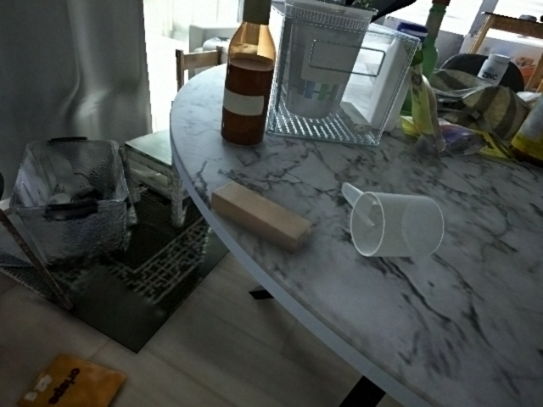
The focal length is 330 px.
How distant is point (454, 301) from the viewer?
215mm

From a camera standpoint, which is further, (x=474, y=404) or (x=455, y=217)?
(x=455, y=217)

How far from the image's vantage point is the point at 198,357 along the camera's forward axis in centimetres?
91.6

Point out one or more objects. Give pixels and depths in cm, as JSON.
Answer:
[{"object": "wooden block", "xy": [292, 233], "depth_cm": 22.1}, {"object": "brown sauce bottle", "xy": [249, 97], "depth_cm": 32.3}, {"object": "storage box", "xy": [86, 220], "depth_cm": 99.2}, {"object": "white measuring scoop", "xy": [391, 221], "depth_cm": 21.0}]

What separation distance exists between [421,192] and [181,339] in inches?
33.44

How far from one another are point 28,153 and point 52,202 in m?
0.189

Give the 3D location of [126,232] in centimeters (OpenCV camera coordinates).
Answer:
(-56.3, 11.4, 126.6)

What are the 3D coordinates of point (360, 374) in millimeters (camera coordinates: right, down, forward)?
(260, 502, 954)

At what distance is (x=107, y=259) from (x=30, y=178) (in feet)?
1.218

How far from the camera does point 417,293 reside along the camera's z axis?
0.215 meters

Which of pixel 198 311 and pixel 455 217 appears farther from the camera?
pixel 198 311

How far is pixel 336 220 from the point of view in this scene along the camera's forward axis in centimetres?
27.0

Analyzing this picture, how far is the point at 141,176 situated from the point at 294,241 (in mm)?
1234

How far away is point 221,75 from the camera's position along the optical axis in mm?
585

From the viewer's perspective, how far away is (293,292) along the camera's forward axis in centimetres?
20.0

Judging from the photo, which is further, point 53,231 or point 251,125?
point 53,231

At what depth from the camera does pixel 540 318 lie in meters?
0.215

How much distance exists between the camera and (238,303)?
1087 mm
